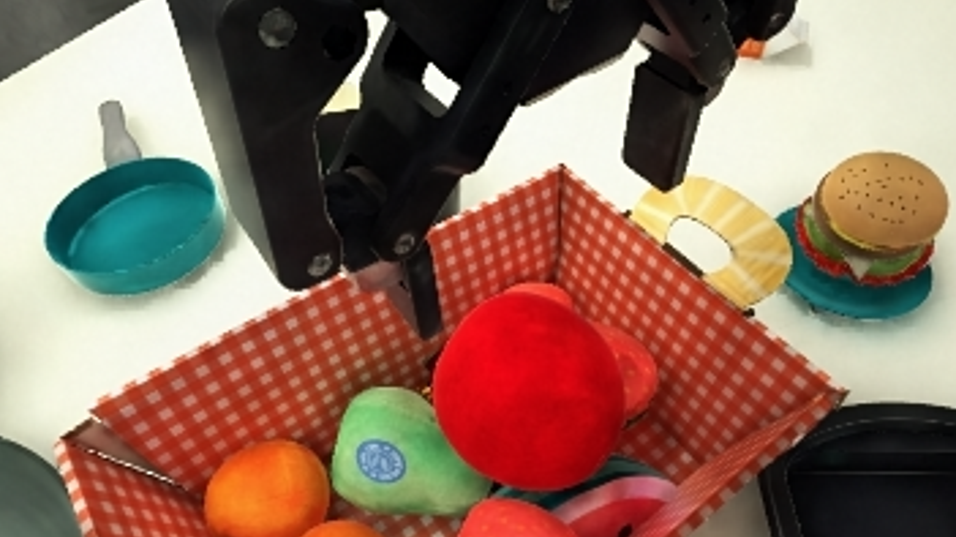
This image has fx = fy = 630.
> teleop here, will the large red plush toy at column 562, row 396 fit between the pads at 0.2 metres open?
yes
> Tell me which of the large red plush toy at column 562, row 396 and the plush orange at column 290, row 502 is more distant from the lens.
the plush orange
